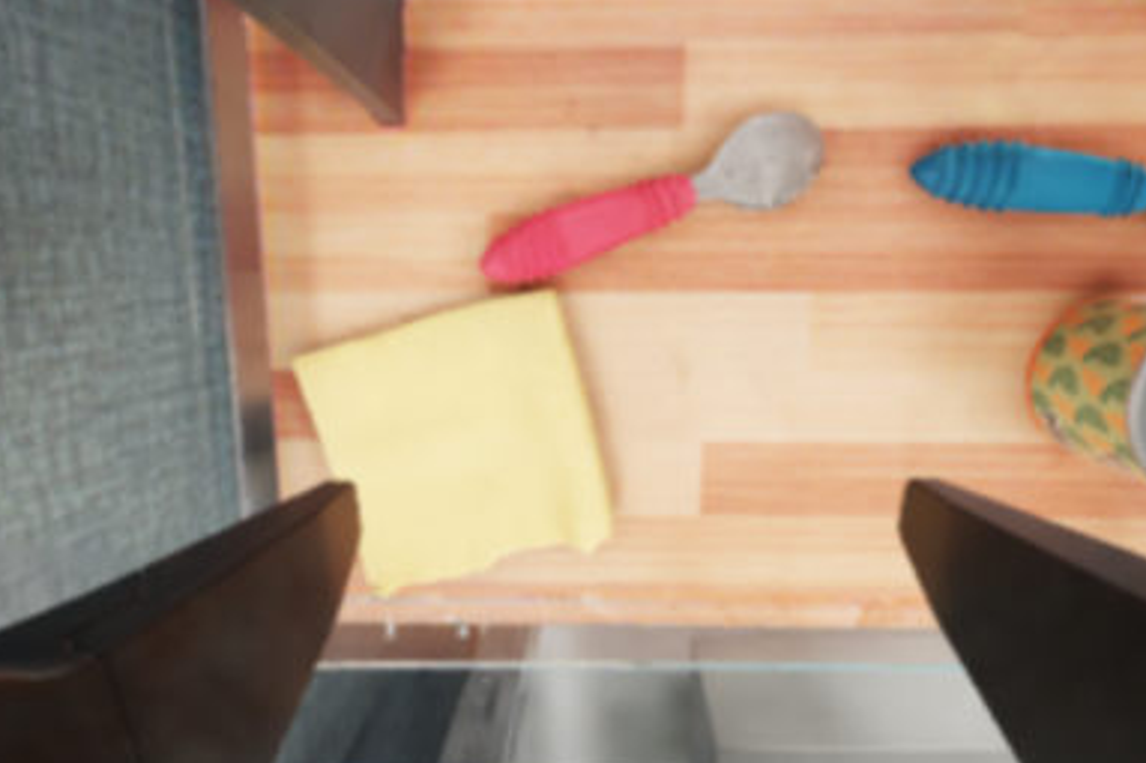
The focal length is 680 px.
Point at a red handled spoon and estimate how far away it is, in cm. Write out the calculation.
Pixel: (752, 154)
Edges: (494, 281), (822, 138)
Span in the image = sqrt((822 - 494)^2 + (281 - 138)^2) = 358 px
Actual span: about 13.1 cm
Depth = focal length * actual span / span in the image = 680 * 13.1 / 358 = 24.9 cm
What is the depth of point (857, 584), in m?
0.286
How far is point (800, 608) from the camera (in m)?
0.289
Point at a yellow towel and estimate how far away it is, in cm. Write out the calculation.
Pixel: (474, 399)
Edges: (421, 318), (492, 565)
Span in the image = sqrt((492 - 421)^2 + (565 - 318)^2) = 257 px
Actual span: about 10.2 cm
Depth = focal length * actual span / span in the image = 680 * 10.2 / 257 = 27.0 cm
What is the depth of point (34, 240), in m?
0.199
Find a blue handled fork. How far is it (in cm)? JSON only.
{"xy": [979, 169], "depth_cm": 24.2}
